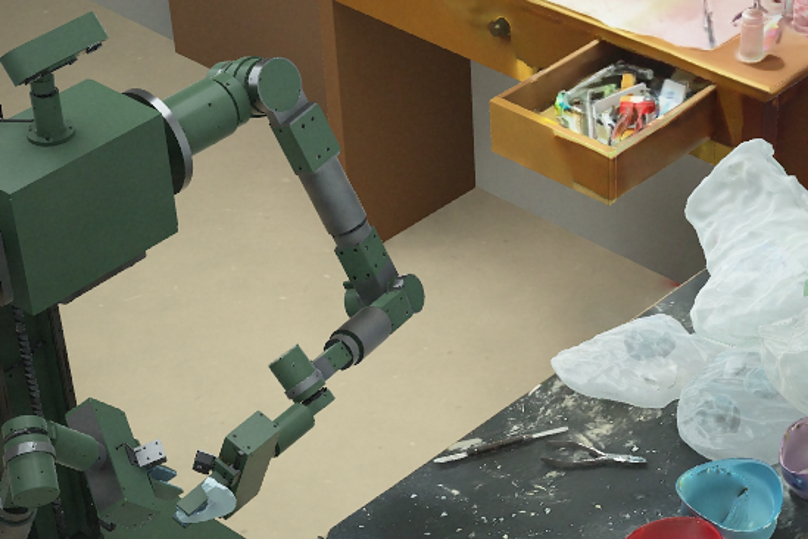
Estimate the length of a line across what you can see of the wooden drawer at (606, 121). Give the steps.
Physical size ≈ 32.4 cm
Edge pixels: (517, 84), (686, 154)
Size in pixels = √((686 − 517)² + (154 − 84)²) = 183 px
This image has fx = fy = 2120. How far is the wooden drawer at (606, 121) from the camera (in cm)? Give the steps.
Depth = focal length × physical size / size in pixels = 2120 × 32.4 / 183 = 375.3 cm
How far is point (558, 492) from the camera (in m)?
2.697
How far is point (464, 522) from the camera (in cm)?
265.8
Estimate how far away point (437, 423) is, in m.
4.289
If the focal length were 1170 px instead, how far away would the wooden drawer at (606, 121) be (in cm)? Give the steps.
Depth = focal length × physical size / size in pixels = 1170 × 32.4 / 183 = 207.1 cm
